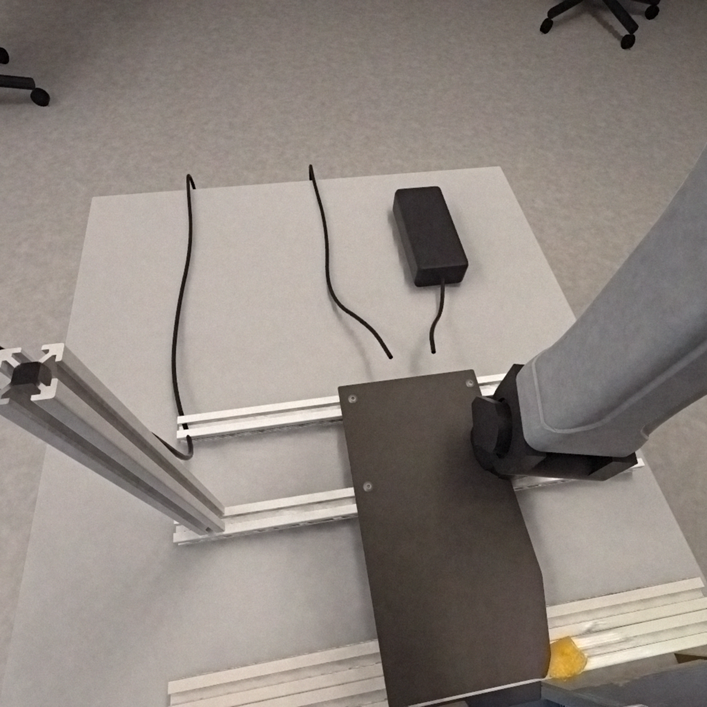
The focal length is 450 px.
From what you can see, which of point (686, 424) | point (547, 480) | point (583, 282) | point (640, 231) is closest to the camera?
point (547, 480)

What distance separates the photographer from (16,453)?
100.5cm

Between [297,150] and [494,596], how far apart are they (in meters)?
1.56

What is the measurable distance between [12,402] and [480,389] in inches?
14.37

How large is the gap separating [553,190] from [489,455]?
1448 mm

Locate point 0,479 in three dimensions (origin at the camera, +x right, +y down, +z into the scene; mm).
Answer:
(-768, 274, 976)

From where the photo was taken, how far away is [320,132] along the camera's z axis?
1637 millimetres

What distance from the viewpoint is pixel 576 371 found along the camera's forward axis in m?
0.23

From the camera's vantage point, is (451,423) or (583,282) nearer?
(451,423)

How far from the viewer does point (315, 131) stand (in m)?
1.64

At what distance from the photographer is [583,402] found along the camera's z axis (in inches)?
8.74

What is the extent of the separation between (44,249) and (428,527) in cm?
142.1

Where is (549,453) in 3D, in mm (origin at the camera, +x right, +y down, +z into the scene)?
(122, 63, 281)

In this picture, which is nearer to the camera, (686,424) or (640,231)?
(686,424)

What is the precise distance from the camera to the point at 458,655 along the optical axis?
0.31 m

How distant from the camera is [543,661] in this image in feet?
1.03

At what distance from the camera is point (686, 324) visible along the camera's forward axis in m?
0.16
